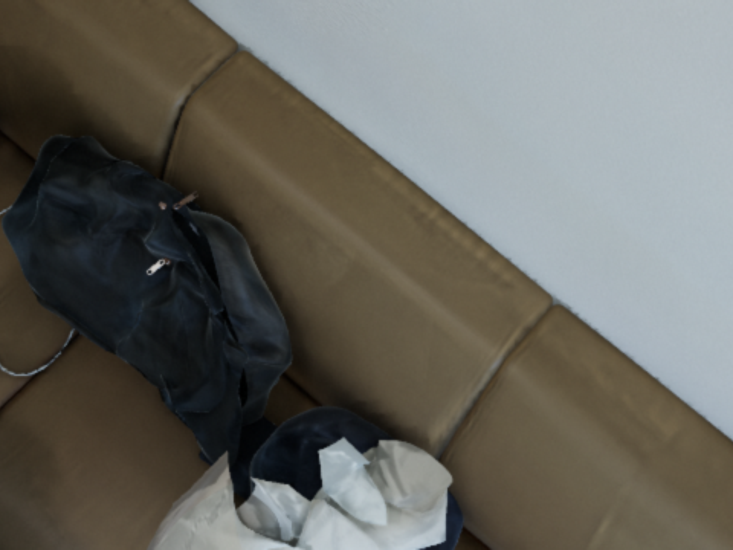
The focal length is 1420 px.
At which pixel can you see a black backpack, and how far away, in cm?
[77,226], 213.1 cm

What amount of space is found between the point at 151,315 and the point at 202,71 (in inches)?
14.90

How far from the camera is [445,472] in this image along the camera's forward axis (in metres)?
2.073

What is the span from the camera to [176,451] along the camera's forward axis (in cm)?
225.9

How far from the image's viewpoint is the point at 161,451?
7.404 feet

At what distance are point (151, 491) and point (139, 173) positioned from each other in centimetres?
50.6

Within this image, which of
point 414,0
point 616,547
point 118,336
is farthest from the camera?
point 118,336

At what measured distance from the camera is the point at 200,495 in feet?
6.572

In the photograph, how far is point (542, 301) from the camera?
1.956m

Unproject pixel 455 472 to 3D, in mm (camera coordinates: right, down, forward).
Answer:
(132, 293, 2101)

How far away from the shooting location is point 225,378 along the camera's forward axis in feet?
7.044

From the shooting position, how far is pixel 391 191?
1.997 metres

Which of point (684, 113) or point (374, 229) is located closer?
point (684, 113)

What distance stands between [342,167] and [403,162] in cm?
8.8

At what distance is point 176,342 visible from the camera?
2.166 meters

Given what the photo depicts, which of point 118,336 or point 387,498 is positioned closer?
point 387,498

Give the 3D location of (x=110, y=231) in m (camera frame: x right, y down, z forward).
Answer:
(-0.383, -0.065, 2.121)

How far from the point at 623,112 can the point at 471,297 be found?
0.529m
